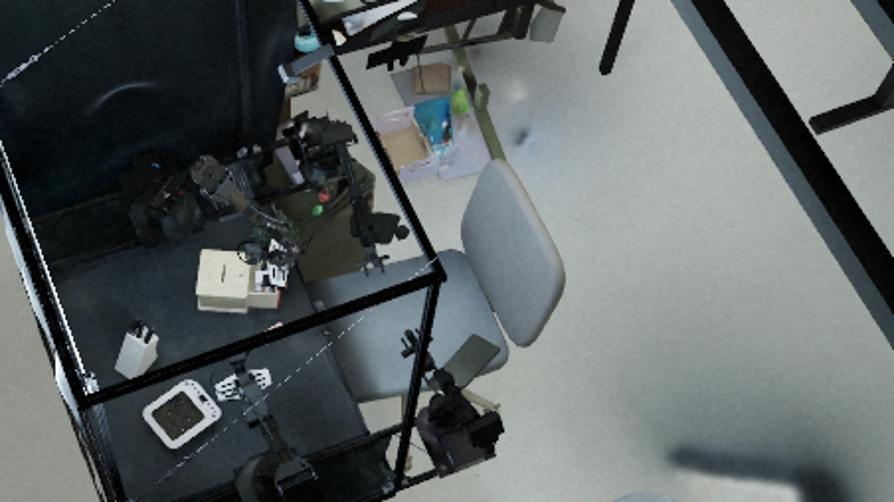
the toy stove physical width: 0.18 meters
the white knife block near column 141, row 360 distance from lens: 4.09 meters
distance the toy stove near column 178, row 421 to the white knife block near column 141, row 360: 0.21 meters
